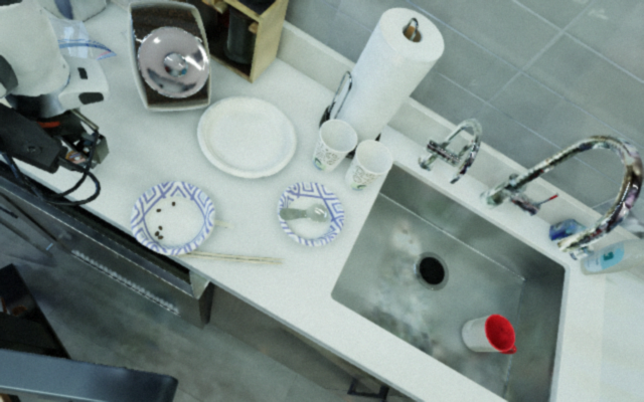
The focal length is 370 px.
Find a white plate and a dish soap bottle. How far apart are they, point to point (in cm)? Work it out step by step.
White plate: at (239, 121), depth ≈ 88.4 cm
Dish soap bottle: at (610, 255), depth ≈ 92.7 cm
Difference in the image plane ≈ 98.1 cm
Depth difference = 92.7 − 88.4 = 4.3 cm
Distance = √(difference in the image plane² + depth difference²) = √(98.1² + 4.3²) = 98.2 cm
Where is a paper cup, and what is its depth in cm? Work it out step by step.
Location: (329, 142)
Edges: (312, 161), (349, 124)
Span in pixels = √((349 − 312)² + (161 − 124)²) = 52 px
Actual span ≈ 12.5 cm
Depth = focal length × actual span ÷ span in pixels = 370 × 12.5 ÷ 52 = 88.9 cm
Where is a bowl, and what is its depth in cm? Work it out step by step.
Location: (184, 227)
Edges: (173, 180), (173, 255)
Span in pixels = 255 − 180 = 75 px
Actual span ≈ 15.0 cm
Depth = focal length × actual span ÷ span in pixels = 370 × 15.0 ÷ 75 = 74.0 cm
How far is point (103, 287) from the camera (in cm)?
141.7
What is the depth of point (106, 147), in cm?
63.5
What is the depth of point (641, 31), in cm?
62.9
